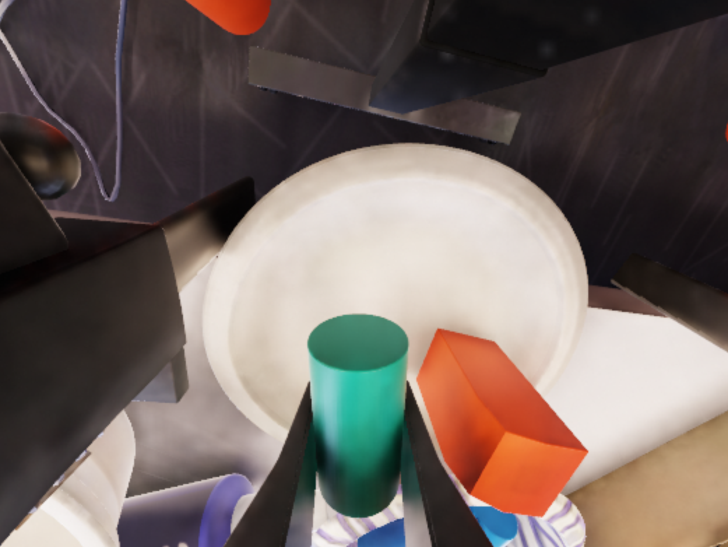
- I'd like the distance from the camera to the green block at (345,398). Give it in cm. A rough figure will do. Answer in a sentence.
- The distance between the lens and the green block at (345,398) is 8 cm.
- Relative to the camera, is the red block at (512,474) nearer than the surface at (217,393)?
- Yes
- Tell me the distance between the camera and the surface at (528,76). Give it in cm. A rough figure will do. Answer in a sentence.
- In camera coordinates, the surface at (528,76) has a depth of 20 cm.
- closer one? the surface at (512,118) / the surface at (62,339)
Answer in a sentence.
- Weighing the surface at (512,118) against the surface at (62,339) for camera distance, the nearer is the surface at (62,339).
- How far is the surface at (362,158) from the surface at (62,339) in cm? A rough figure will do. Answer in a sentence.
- The distance separating the surface at (362,158) and the surface at (62,339) is roughly 8 cm.
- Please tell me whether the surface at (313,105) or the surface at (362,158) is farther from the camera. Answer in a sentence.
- When the surface at (313,105) and the surface at (362,158) are compared by camera distance, the farther is the surface at (313,105).
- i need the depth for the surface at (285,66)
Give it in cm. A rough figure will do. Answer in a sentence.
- From where the picture was taken, the surface at (285,66) is about 66 cm away.
